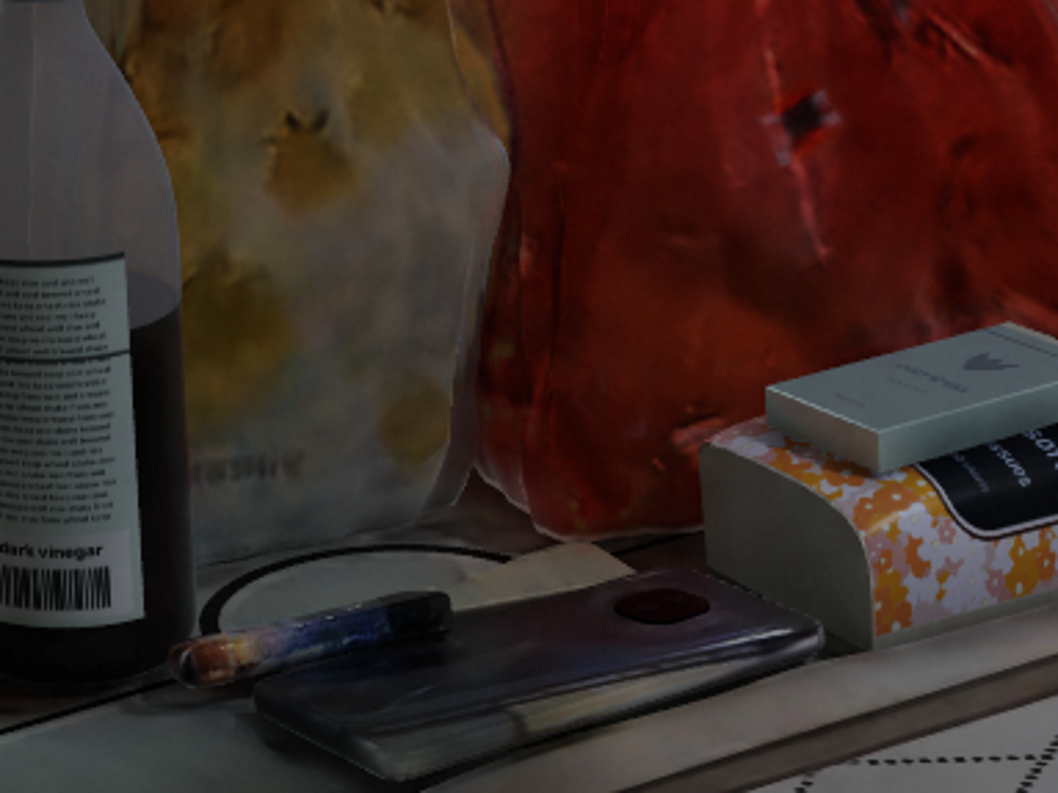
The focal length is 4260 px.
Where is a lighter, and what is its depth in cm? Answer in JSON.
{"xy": [429, 620], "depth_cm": 127.6}
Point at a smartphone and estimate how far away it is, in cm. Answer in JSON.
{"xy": [421, 692], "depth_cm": 124.0}
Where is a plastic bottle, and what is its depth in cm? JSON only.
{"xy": [20, 302], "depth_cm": 124.9}
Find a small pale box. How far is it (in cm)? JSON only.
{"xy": [929, 410], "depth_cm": 130.1}
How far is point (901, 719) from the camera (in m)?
1.235
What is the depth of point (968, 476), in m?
1.294
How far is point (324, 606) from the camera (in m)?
1.344
